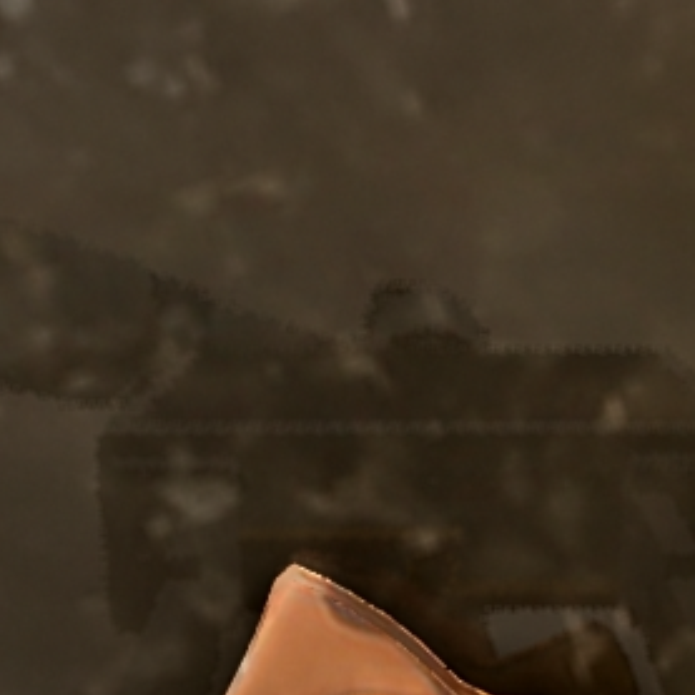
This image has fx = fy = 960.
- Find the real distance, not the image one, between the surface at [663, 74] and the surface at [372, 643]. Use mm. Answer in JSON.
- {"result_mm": 76}
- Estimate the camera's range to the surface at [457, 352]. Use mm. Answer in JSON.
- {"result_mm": 117}
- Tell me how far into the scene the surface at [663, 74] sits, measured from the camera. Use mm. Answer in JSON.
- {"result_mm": 108}
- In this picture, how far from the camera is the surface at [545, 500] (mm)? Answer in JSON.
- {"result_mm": 121}
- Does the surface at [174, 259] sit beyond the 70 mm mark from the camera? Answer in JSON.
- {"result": true}
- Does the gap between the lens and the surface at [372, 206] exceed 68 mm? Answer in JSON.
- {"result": true}
